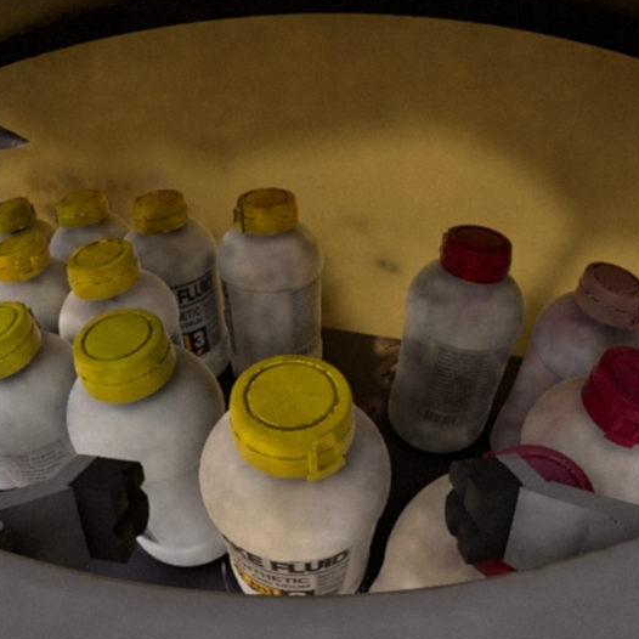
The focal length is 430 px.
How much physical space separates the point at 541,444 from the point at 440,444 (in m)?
0.130

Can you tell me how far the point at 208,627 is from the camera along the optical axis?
1.22 inches

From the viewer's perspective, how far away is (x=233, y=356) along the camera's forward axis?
1.122ft

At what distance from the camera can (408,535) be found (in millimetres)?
131

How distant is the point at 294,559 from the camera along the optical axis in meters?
0.139

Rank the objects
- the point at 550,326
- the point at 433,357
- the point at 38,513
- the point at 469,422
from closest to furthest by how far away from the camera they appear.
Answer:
the point at 38,513 < the point at 550,326 < the point at 433,357 < the point at 469,422

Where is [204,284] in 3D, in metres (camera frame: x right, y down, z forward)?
(-0.084, -0.025, 0.308)

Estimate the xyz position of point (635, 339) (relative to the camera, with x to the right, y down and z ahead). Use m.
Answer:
(0.179, 0.014, 0.198)

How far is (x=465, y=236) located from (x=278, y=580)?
0.665ft

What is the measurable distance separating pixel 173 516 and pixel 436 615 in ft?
0.617

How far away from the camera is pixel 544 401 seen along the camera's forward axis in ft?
0.586

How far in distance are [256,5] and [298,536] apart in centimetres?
33.1

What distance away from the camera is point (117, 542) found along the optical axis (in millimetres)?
70

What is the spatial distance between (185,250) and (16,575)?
271mm

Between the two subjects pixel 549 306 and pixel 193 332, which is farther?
pixel 193 332

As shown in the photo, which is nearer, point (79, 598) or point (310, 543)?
point (79, 598)

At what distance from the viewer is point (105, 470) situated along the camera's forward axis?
0.076 m

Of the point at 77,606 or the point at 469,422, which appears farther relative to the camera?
the point at 469,422

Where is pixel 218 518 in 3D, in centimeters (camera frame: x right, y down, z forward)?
(-3.6, 7.3, 14.4)

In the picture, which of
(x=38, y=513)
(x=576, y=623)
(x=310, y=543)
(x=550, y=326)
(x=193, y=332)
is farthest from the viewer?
(x=193, y=332)

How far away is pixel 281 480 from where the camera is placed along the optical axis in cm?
13.8

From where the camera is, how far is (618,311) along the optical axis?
191 mm

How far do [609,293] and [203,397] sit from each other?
20.8 cm
